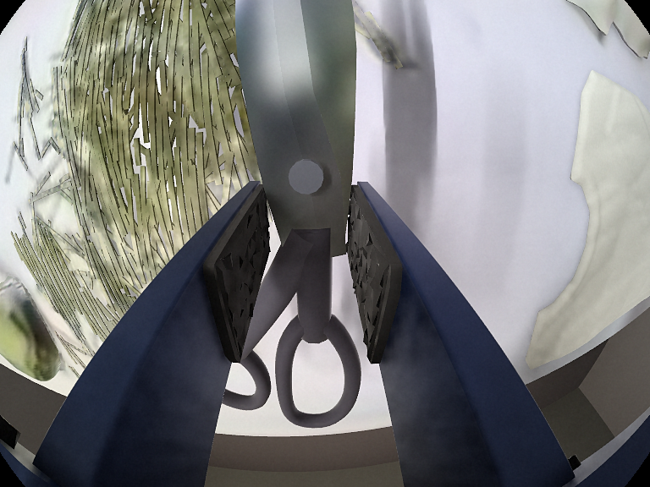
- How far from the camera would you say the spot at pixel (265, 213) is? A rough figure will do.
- 8 cm
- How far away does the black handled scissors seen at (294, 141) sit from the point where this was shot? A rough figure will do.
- 7 cm
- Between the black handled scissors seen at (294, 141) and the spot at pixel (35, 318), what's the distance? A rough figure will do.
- 41 cm
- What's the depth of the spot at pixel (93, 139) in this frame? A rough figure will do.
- 13 cm
